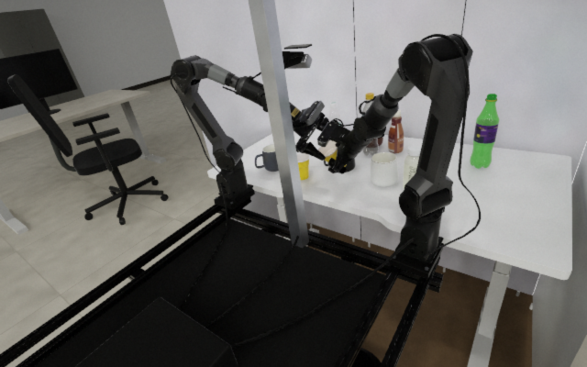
Input: Estimate how far from the lens the point at (368, 183) is.
[a] 107cm [b] 32cm [c] 58cm [d] 197cm
Output: a
Input: How far is the brown coffee bottle seen at (395, 145) from where the picture was taken?
[a] 121cm [b] 178cm
Output: a
Input: Give an estimate of the distance between the green soda bottle seen at (490, 112) and the point at (176, 20).
[a] 178cm [b] 279cm [c] 114cm
Output: c
Input: Which is farther out, the point at (289, 295) or the green soda bottle seen at (490, 112)?
[a] the green soda bottle seen at (490, 112) [b] the point at (289, 295)
Output: a
Input: How much distance separates the camera from the white cup seen at (385, 164)?
[a] 50cm [b] 100cm [c] 199cm [d] 398cm
Output: b
Input: Distance from the point at (432, 215) to the brown coffee bottle seen at (395, 145)?
[a] 61cm [b] 96cm
Output: a
Input: If I'm looking through this camera, how far away is the point at (581, 305)?
[a] 35cm [b] 16cm [c] 7cm [d] 76cm
Output: d
Input: Need depth of the point at (432, 215) from the camera.
[a] 18cm [b] 35cm [c] 10cm [d] 66cm
Output: d
